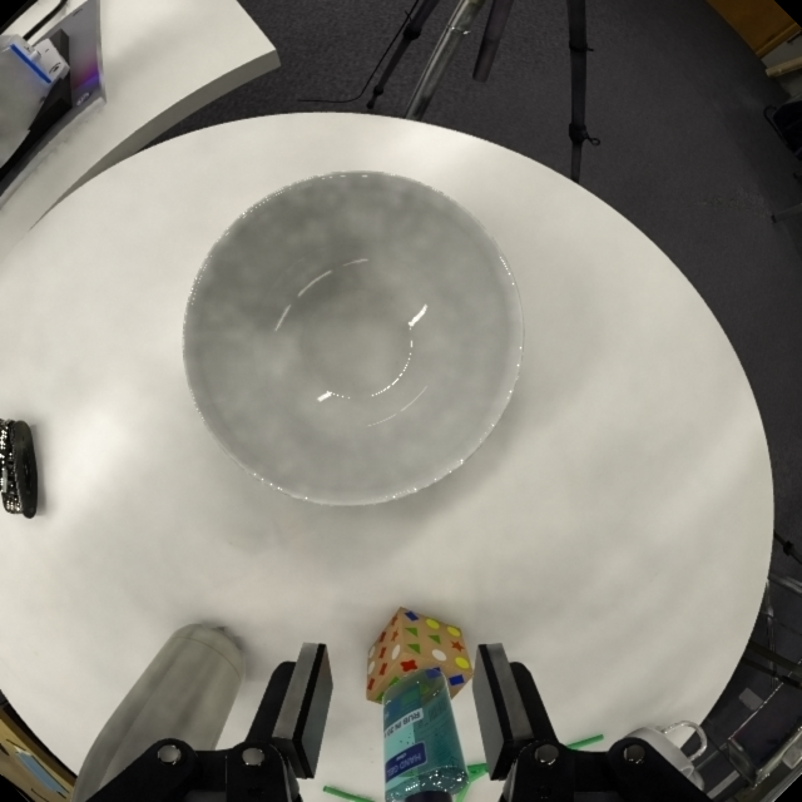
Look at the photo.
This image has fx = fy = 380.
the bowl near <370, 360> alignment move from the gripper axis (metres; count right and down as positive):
(-0.018, -0.090)
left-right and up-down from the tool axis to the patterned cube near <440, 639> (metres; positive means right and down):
(0.028, 0.099)
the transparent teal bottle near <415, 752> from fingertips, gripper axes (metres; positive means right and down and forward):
(0.008, 0.097, 0.023)
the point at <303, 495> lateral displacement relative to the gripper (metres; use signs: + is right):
-0.042
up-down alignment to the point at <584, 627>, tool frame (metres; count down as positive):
0.134
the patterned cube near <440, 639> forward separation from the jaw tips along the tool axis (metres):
0.118
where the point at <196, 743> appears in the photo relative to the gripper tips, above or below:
below
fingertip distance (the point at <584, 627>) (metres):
0.256
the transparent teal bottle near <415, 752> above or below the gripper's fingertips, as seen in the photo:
below
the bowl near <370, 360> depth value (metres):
0.229
